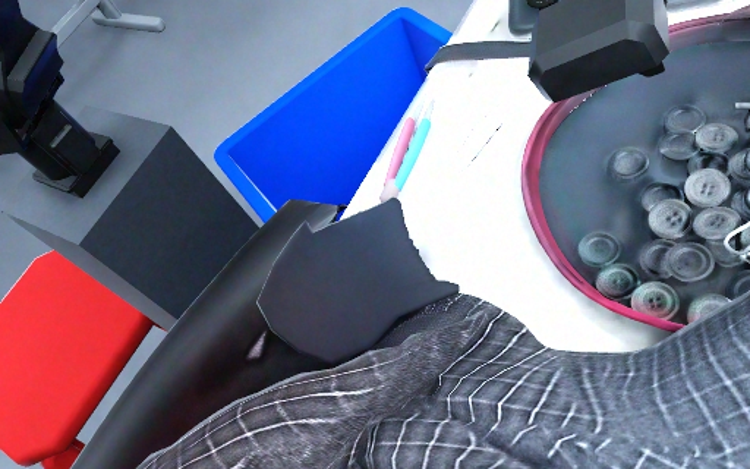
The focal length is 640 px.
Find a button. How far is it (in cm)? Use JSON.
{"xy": [626, 169], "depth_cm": 41.0}
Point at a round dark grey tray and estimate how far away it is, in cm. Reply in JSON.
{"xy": [569, 202], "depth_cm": 41.4}
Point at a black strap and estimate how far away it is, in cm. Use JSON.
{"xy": [501, 52], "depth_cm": 50.9}
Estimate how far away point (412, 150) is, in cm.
47.2
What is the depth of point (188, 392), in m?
0.438
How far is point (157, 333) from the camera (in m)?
1.466
